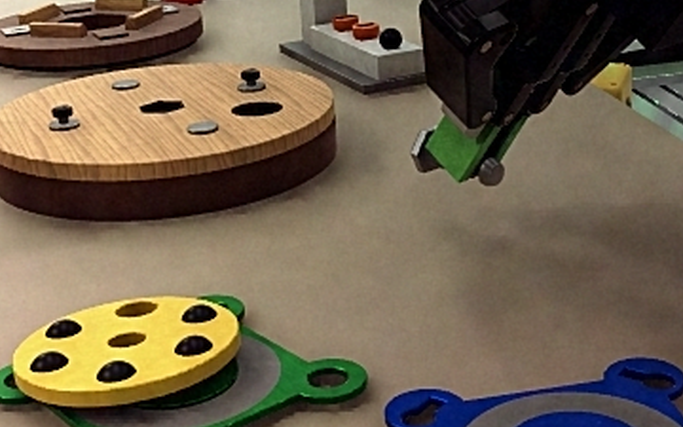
Could you work out the distance between the round wooden disc at pixel column 84, row 160 and the light grey block at pixel column 374, row 69?
(A) 23.3 centimeters (B) 76.2 centimeters (C) 12.9 centimeters (D) 42.1 centimeters
Answer: (A) 23.3 centimeters
Out of the light grey block at pixel column 374, row 69 and the round wooden disc at pixel column 84, row 160, which one is the farther away?
(A) the round wooden disc (B) the light grey block
Answer: (B) the light grey block
How far is pixel column 558, row 27 from where the picture was taken?
(A) 89.7 centimeters (B) 44.3 centimeters
Answer: (B) 44.3 centimeters
If you measured straight from pixel column 97, row 207 to pixel column 558, row 27 with a ruler, what would you get?
(A) 23.2 centimeters (B) 12.1 centimeters (C) 44.4 centimeters
Answer: (A) 23.2 centimeters
Pixel column 448, row 291 and the yellow disc at pixel column 74, row 357: which one is nearer to the camera?
(A) pixel column 448, row 291 (B) the yellow disc at pixel column 74, row 357
Answer: (B) the yellow disc at pixel column 74, row 357
